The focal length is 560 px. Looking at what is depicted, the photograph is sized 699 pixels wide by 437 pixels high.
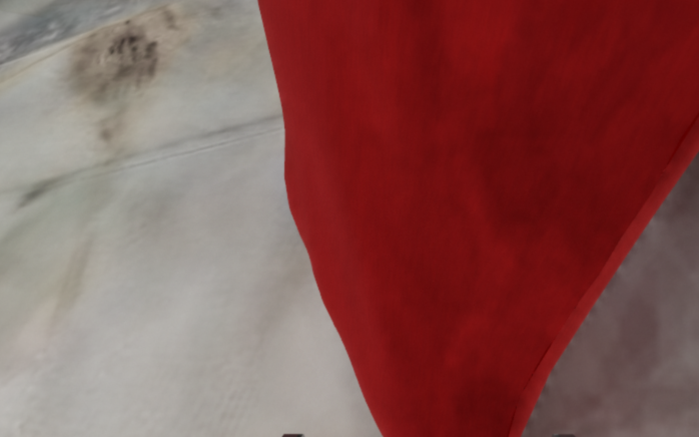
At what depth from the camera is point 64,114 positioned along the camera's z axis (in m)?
0.562

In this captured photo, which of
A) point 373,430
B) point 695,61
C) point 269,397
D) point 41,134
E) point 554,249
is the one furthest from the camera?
point 41,134

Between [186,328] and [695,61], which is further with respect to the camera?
[186,328]

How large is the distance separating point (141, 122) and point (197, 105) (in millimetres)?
52

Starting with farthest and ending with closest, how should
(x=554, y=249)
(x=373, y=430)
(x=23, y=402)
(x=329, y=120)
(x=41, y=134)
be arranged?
(x=41, y=134), (x=23, y=402), (x=373, y=430), (x=329, y=120), (x=554, y=249)

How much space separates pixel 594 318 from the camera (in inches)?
10.35

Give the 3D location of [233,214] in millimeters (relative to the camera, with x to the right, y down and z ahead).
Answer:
(-79, -2, 395)

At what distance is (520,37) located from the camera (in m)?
0.103

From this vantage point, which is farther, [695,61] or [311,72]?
[311,72]

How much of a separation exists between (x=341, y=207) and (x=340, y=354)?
0.442ft

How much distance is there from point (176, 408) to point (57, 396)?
0.266 feet

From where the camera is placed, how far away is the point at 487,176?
12.5 centimetres

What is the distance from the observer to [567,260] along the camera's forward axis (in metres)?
0.132

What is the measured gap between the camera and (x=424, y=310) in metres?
0.171

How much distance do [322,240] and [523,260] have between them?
9.5cm

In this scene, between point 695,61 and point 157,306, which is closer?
point 695,61

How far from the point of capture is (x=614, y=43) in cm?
10.0

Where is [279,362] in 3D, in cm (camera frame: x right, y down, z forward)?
(-3.7, 7.8, 30.2)

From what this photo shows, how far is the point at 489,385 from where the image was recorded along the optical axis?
171 mm

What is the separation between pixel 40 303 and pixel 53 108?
0.257m

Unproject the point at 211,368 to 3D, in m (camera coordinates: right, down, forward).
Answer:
(-0.076, 0.084, 0.314)

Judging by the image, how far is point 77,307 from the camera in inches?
14.93
